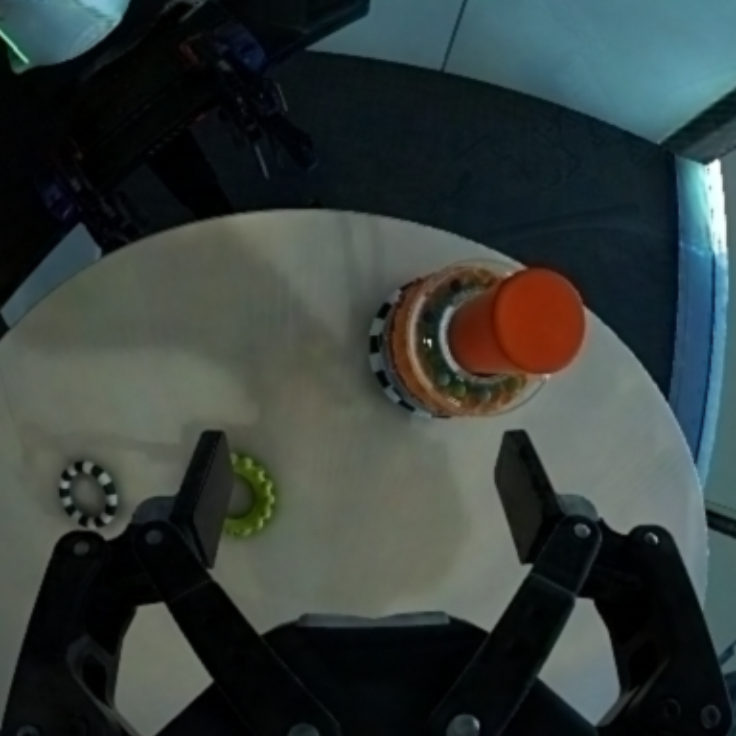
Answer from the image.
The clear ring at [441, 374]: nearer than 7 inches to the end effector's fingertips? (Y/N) Y
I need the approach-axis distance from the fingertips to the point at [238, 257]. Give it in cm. 22.4
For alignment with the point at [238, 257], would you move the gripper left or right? left
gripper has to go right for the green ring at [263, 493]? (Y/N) N
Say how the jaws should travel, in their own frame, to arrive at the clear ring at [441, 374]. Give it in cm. 4.0 right / 2.1 down / 6.7 forward
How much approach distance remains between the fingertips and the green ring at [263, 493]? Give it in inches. 4.6
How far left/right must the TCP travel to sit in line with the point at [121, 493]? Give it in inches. 7.9 left
